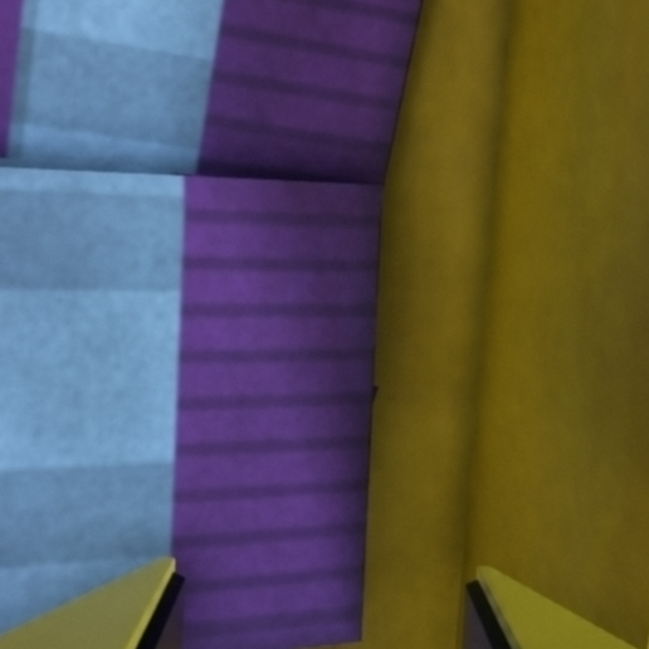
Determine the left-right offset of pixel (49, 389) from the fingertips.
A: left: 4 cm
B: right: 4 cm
A
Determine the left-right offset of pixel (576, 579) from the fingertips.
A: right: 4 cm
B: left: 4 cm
A
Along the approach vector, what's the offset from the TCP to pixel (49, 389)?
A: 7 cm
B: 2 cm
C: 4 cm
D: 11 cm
B
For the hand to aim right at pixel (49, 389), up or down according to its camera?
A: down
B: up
B
